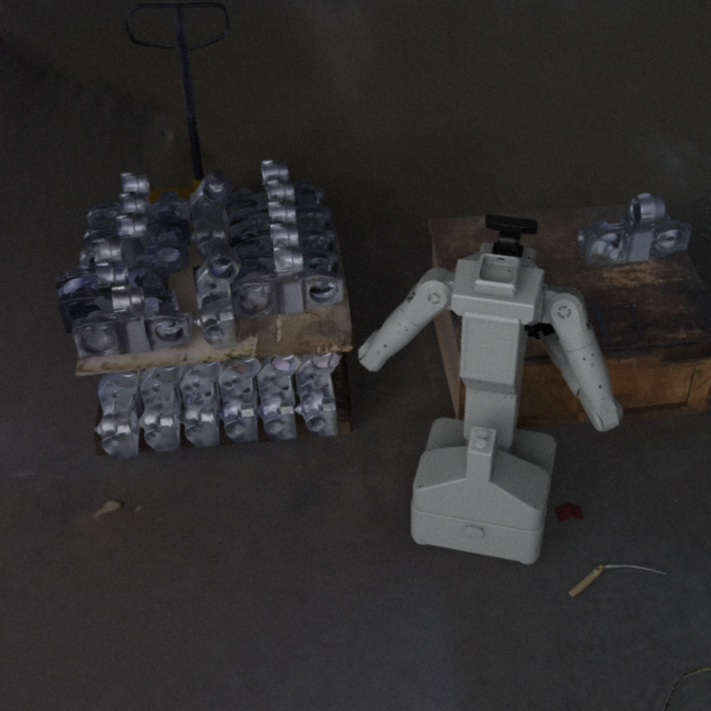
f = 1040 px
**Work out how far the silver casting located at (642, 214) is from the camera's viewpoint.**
I'd say 4.27 m.

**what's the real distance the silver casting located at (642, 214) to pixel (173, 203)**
Best guess: 2.08 m.

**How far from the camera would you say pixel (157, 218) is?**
It's roughly 4.79 m from the lens.

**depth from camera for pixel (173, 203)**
I'd say 4.75 m.

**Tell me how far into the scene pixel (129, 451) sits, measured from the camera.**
Close to 4.26 m.

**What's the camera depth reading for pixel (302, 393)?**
About 4.35 m.

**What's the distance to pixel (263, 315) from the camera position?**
About 4.38 m.

